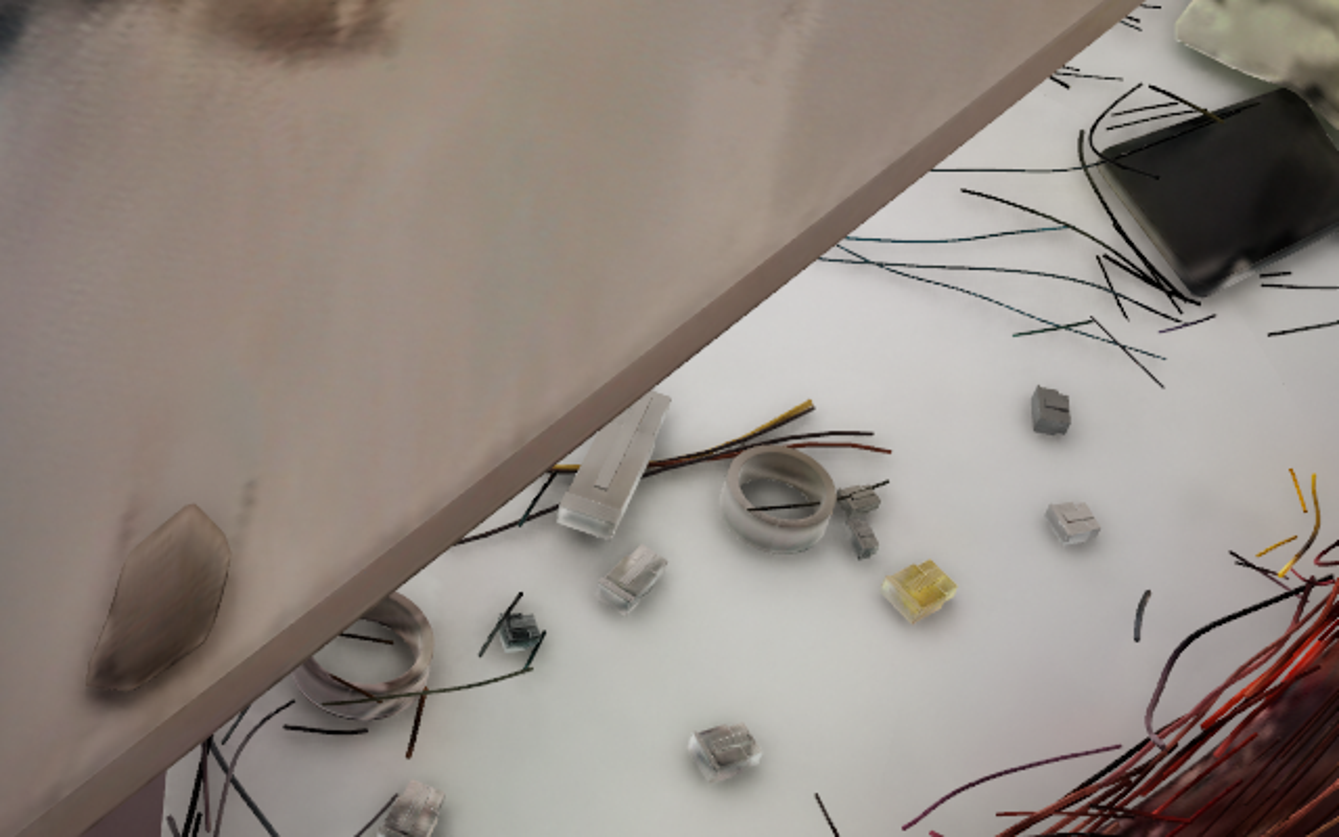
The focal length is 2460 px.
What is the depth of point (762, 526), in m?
0.967
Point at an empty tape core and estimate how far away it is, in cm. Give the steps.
Location: (819, 486)
Edges: (723, 481), (830, 517)
Apparent size = √((830 − 723)² + (517 − 481)²) = 113 px
Physical size ≈ 4.4 cm
Distance from the camera = focal length × physical size ÷ apparent size = 2460 × 4.4 ÷ 113 = 95.8 cm
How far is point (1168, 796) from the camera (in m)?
0.916
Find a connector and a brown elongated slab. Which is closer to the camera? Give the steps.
Connector: pixel (737, 750), depth ≈ 89.5 cm
Brown elongated slab: pixel (149, 595), depth ≈ 45.0 cm
Comparison: 45.0 < 89.5
Closer: brown elongated slab
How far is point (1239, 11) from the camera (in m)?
1.287
